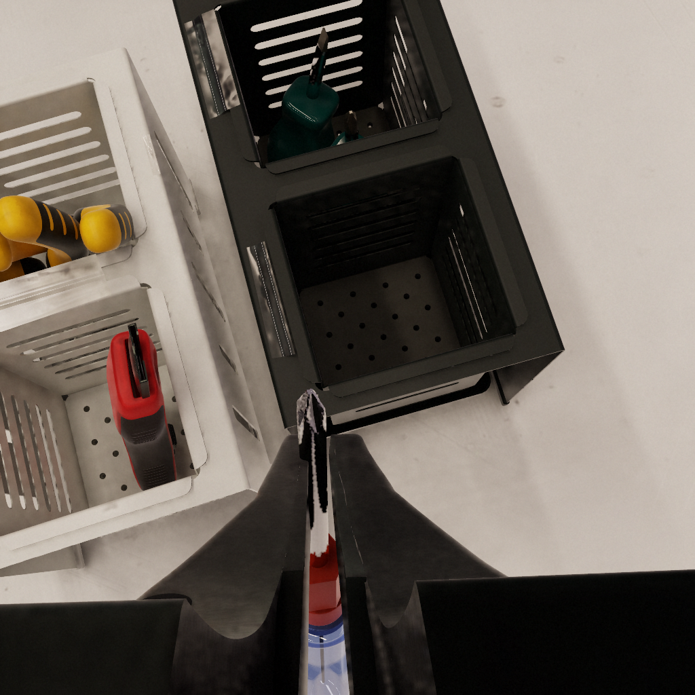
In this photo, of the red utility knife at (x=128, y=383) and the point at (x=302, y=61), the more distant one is the point at (x=302, y=61).
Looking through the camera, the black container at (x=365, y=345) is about 15.9 inches away.
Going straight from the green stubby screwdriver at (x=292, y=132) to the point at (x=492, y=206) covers 4.9 inches.
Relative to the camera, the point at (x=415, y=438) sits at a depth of 16.2 inches.
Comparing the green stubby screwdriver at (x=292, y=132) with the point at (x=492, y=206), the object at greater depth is the green stubby screwdriver at (x=292, y=132).
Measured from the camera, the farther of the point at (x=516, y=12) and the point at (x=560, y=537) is the point at (x=516, y=12).
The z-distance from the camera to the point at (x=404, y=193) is 12.9 inches.
